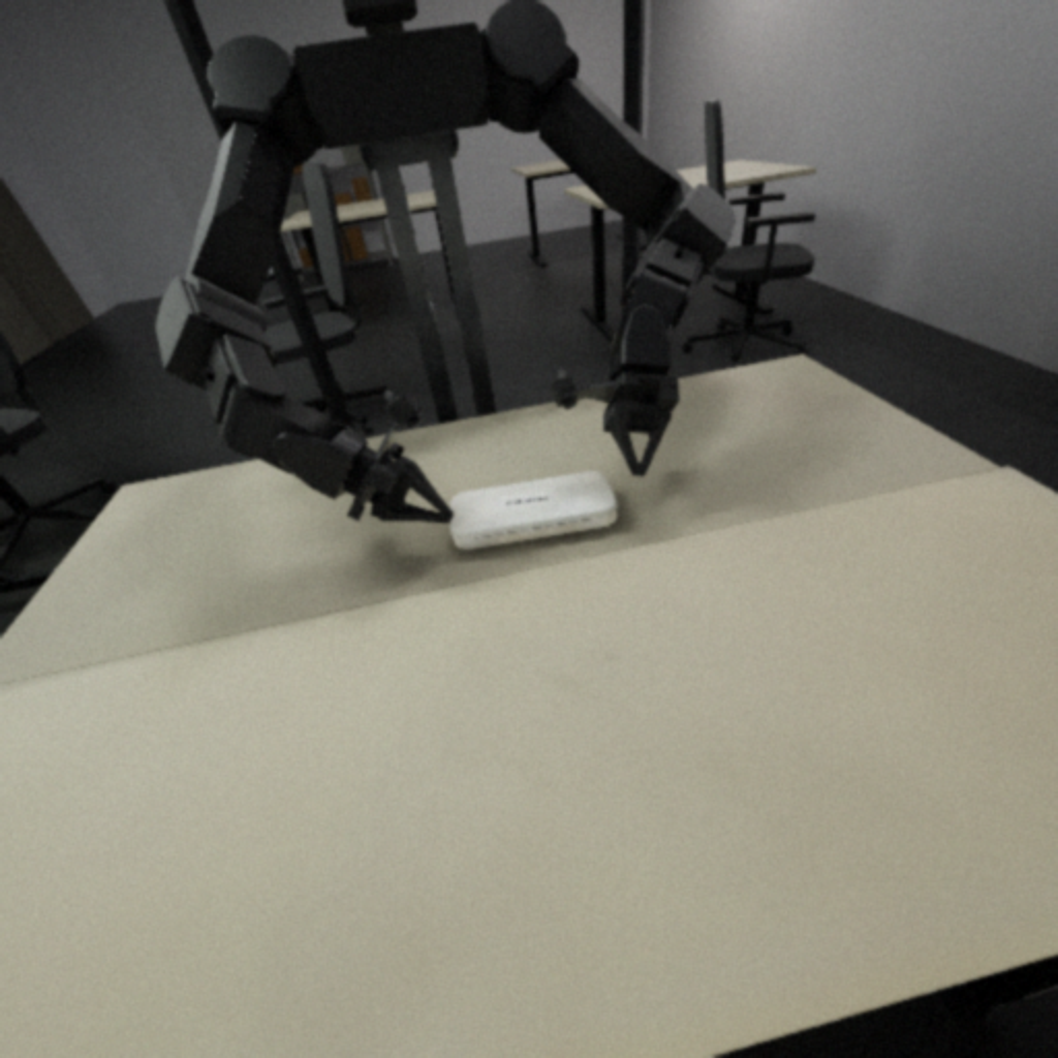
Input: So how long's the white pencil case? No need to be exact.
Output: around 20 centimeters
